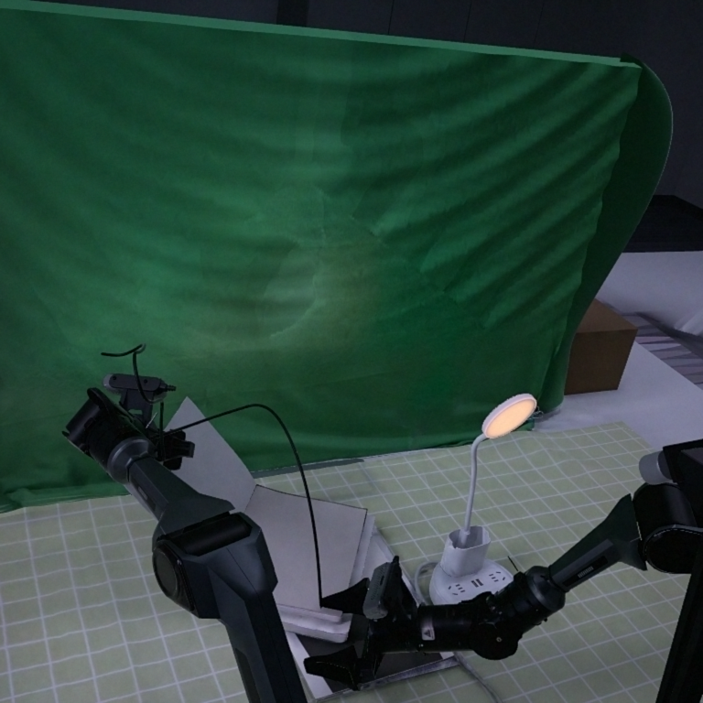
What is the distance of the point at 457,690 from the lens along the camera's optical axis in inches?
43.19

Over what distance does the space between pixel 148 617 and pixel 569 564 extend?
1.858 ft

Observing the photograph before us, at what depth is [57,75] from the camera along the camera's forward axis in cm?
102.8

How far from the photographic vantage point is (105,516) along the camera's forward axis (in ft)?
4.235

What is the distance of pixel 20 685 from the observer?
39.72 inches

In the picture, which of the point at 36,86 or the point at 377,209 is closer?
the point at 36,86

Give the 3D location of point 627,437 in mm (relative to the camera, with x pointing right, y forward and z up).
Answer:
(575, 1734, -178)

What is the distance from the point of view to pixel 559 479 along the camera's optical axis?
1563 millimetres

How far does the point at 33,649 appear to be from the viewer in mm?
1057

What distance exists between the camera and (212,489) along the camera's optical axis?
1230 millimetres

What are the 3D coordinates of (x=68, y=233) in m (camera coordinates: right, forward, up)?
(-0.386, 1.133, 0.160)

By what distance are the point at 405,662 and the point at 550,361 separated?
712mm

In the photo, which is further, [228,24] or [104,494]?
[104,494]

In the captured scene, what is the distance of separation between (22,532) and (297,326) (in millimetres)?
521

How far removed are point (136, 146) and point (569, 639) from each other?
3.021ft

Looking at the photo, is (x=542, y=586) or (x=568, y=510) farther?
(x=568, y=510)

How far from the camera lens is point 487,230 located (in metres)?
1.409
